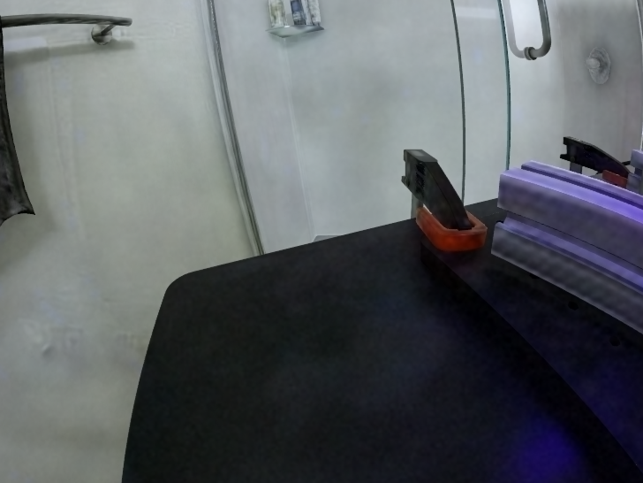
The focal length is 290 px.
What's the z-distance of the point at (468, 51) from the camera?
Options: 61.4cm | 110.7cm
-> 110.7cm
Could you estimate how far the point at (107, 331) is from the camera?
Options: 46.2cm | 68.9cm | 31.0cm | 20.8cm
-> 46.2cm
Depth-wise, which is further back, the point at (382, 245) or the point at (540, 404)?
Options: the point at (382, 245) | the point at (540, 404)
-> the point at (382, 245)
